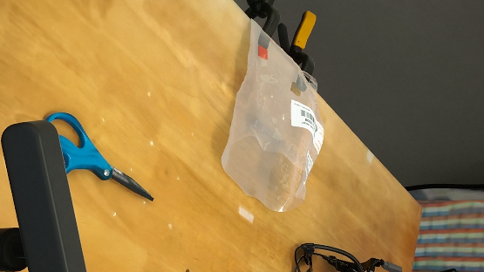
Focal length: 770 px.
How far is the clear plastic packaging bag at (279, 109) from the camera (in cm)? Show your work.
True size ≈ 24.1 cm
Opposite edges: (260, 202), (291, 58)
Size in pixels = sqrt((291 - 260)^2 + (202 - 58)^2) = 147 px
Depth = focal length * true size / size in pixels = 770 * 24.1 / 147 = 126.2 cm
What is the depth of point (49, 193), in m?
0.51
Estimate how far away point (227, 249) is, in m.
1.21
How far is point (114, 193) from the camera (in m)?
1.04
